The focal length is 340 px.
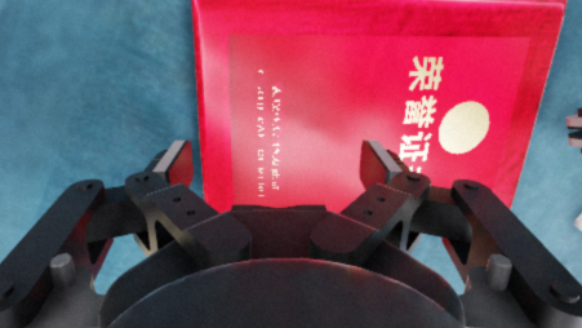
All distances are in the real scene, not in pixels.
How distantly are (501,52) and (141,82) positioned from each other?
0.687ft

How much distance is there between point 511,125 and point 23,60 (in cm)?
28.5

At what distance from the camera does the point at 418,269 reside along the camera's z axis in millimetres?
89

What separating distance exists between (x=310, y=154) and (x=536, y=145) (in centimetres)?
17.7

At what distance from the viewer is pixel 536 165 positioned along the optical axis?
10.51 inches

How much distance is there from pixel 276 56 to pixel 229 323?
15.1 cm

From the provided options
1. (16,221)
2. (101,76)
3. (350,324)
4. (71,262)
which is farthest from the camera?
(16,221)

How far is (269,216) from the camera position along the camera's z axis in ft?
0.351

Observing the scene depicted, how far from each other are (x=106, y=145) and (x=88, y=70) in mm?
41

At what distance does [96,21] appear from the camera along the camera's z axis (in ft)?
0.499

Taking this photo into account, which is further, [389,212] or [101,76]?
[101,76]

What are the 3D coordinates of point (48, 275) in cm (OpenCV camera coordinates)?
(-6.0, 2.7, 8.4)

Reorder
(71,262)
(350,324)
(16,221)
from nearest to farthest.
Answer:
(350,324) < (71,262) < (16,221)

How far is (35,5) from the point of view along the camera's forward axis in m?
0.143

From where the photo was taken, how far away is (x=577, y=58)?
23.4 cm

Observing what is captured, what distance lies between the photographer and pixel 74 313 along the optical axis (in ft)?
0.266

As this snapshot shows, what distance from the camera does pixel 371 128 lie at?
20.3 centimetres

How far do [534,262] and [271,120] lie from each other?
0.423ft

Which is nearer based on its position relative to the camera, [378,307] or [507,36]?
[378,307]

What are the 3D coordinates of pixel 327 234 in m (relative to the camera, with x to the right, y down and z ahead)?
(0.008, 0.016, 0.086)

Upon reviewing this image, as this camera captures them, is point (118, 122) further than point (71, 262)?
Yes

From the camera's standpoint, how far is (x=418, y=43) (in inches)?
7.42

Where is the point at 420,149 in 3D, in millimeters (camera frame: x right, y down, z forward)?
(80, -12, 218)
